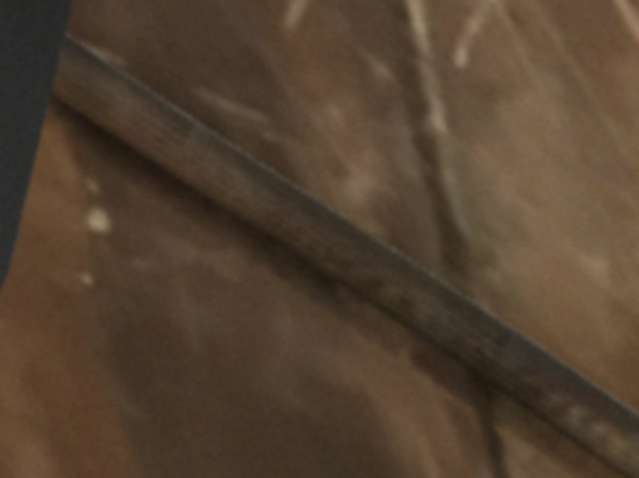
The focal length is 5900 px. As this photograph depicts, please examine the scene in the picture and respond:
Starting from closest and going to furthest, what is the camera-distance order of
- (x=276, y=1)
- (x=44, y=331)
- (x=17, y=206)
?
(x=17, y=206) < (x=44, y=331) < (x=276, y=1)

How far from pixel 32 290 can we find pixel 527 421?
0.178 feet

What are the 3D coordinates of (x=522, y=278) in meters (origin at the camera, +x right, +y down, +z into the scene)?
(0.020, 0.004, 0.591)

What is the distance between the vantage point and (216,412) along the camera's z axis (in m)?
0.563

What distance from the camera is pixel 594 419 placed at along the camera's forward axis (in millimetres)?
578

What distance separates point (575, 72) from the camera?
1.999 ft

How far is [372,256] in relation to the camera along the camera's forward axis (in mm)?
574

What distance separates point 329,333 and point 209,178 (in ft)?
0.064

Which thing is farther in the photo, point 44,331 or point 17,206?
point 44,331

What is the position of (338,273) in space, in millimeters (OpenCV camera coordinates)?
(2, 3, 574)

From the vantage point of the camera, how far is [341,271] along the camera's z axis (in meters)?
0.574

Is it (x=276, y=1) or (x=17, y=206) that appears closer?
(x=17, y=206)

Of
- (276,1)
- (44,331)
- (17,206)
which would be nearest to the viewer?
(17,206)

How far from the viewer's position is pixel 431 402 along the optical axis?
577mm

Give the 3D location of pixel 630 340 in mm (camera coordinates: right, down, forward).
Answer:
(31, 10, 594)

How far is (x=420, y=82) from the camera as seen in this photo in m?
0.598

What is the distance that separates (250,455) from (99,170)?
0.032 metres

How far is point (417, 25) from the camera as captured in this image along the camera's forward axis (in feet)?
1.974

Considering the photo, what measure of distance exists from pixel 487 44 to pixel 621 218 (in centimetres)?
2.3

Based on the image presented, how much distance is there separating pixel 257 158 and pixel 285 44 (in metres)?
0.015

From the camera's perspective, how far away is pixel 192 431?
1.837ft

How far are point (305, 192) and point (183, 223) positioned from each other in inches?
0.49
